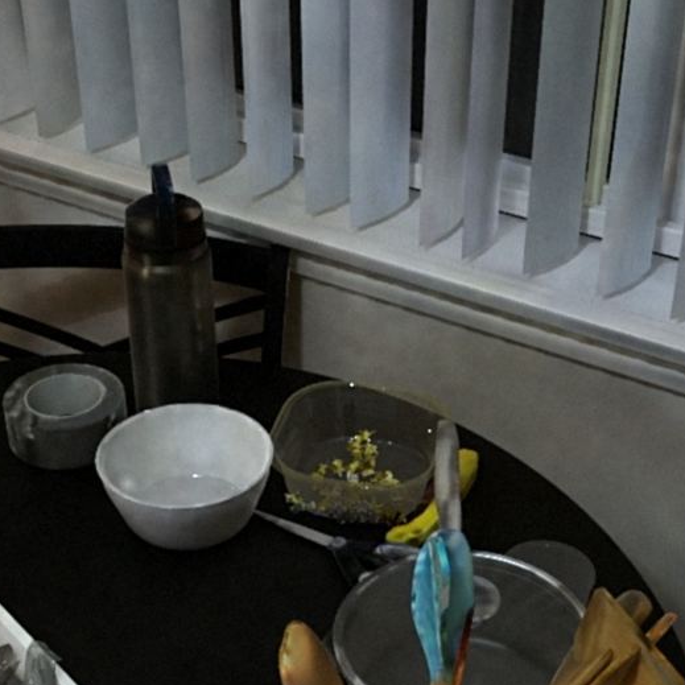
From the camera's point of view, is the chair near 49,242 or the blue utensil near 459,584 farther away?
The more distant is the chair.
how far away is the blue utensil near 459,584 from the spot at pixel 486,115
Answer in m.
Somewhere around 0.62 m.
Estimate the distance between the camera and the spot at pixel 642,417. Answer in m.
Roughly 1.42 m from the viewpoint.
